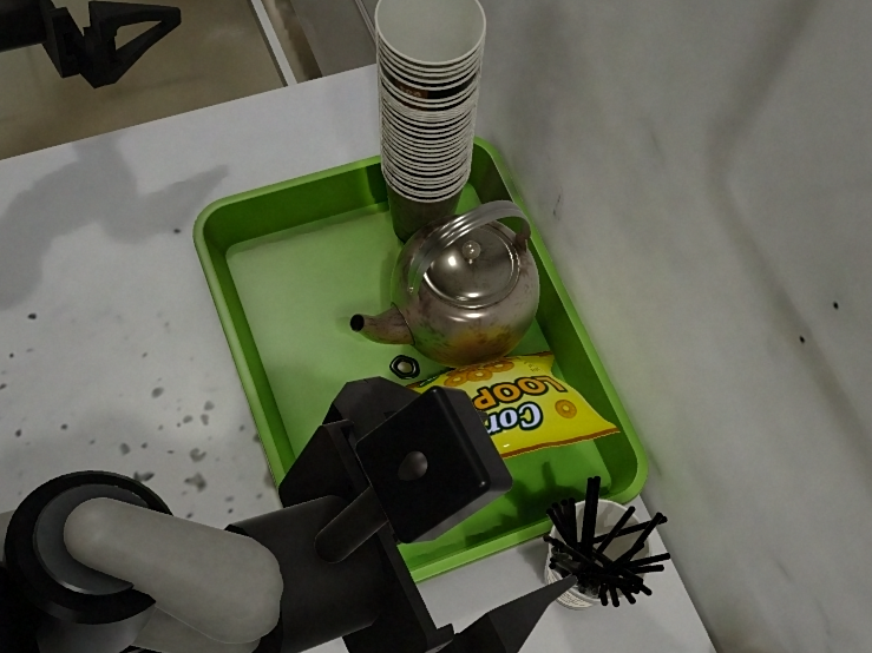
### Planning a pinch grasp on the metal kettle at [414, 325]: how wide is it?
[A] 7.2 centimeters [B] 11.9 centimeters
[B]

